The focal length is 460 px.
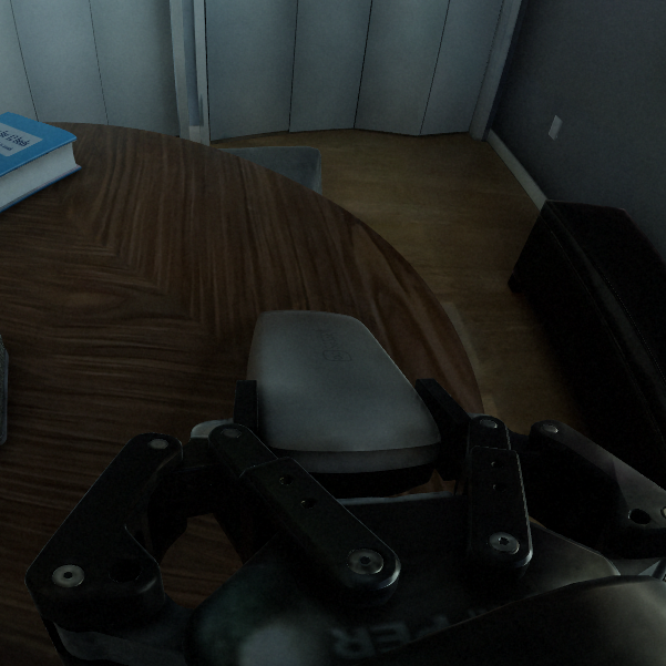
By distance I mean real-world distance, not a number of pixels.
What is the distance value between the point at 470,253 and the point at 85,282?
5.986 feet

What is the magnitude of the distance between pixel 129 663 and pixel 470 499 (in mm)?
73

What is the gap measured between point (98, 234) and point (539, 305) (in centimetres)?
159.6

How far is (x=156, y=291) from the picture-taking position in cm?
28.7

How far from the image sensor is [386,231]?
6.288 ft

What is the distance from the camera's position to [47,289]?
271mm

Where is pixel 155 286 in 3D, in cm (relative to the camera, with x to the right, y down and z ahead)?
(-11.8, -3.1, 29.1)

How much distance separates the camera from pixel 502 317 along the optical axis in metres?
1.71

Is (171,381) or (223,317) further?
(223,317)

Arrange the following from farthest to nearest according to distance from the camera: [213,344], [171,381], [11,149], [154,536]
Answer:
[11,149]
[213,344]
[171,381]
[154,536]

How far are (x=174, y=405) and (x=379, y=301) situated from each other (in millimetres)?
154

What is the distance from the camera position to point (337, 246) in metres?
0.35

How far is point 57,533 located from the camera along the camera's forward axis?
0.226 ft

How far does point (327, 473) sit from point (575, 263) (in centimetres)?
150.0

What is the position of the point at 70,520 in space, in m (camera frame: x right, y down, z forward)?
(-0.049, 0.037, 0.073)

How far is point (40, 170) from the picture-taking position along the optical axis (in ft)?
1.10

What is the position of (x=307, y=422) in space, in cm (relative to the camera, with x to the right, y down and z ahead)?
(-0.7, 2.7, 13.7)

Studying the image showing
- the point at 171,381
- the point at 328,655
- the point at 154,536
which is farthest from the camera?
the point at 171,381

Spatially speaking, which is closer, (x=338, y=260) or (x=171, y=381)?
(x=171, y=381)

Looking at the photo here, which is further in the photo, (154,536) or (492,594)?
(154,536)

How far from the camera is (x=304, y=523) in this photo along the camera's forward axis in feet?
0.25

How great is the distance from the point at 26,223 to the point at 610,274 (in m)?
1.47

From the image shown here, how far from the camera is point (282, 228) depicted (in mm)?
353
